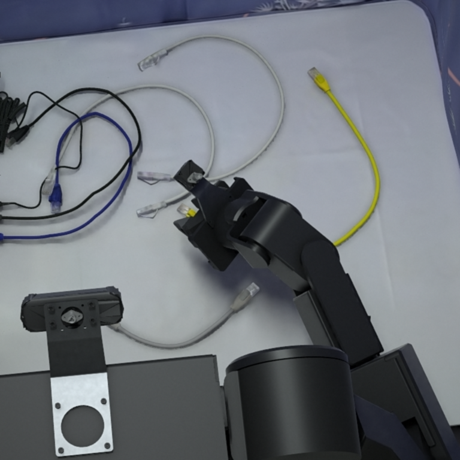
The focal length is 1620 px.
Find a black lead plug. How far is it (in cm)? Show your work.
Position in the image: (23, 131)
Edges: (5, 142), (29, 126)
Span in the image = √((29 - 5)² + (142 - 126)²) = 29 px
True span ≈ 3.8 cm
Distance from the camera = focal length × true span / span in the image = 1620 × 3.8 / 29 = 212.3 cm
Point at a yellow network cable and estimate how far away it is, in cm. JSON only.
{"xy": [377, 185], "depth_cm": 211.9}
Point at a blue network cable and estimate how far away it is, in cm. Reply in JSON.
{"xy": [37, 237], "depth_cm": 207.3}
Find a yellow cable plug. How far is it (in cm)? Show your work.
Position in the image: (321, 82)
Edges: (310, 68), (327, 91)
Span in the image = √((327 - 310)² + (91 - 68)²) = 29 px
True span ≈ 4.0 cm
Distance from the camera = focal length × true span / span in the image = 1620 × 4.0 / 29 = 223.4 cm
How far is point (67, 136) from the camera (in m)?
2.14
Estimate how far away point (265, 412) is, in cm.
150.8
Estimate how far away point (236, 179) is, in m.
1.96
